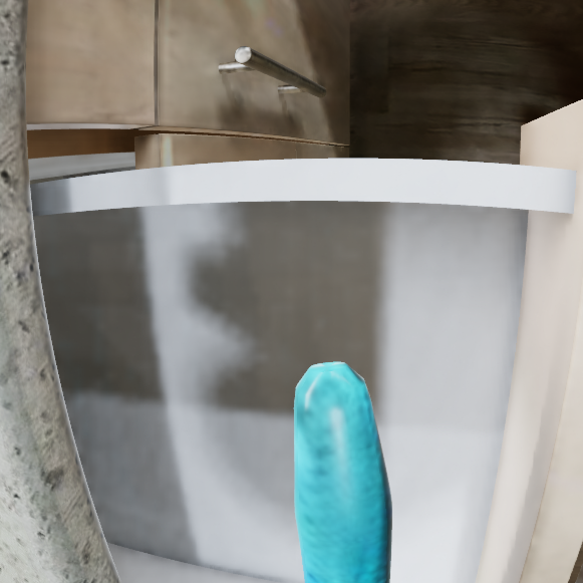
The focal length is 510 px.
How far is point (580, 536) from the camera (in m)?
0.145
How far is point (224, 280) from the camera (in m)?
0.236
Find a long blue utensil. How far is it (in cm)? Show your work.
Pixel: (341, 544)
Opposite edges: (298, 531), (392, 531)
Apparent size = 392 − 298 = 94 px
Real size ≈ 1.9 cm
Depth = focal length × real size ÷ apparent size = 510 × 1.9 ÷ 94 = 10.3 cm
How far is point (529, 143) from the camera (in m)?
0.194
